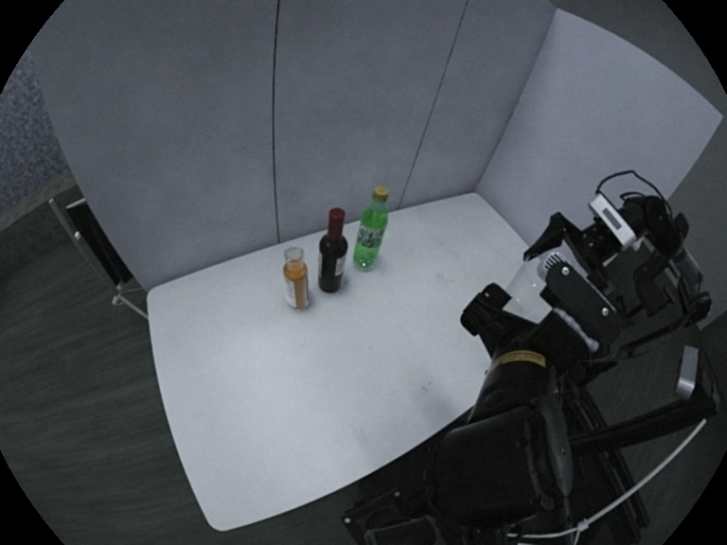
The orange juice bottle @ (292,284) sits 21.2 inches from the camera.
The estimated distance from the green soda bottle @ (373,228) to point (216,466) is 23.5 inches.
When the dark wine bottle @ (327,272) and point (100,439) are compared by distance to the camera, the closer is the dark wine bottle @ (327,272).
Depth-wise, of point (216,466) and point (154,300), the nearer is point (216,466).
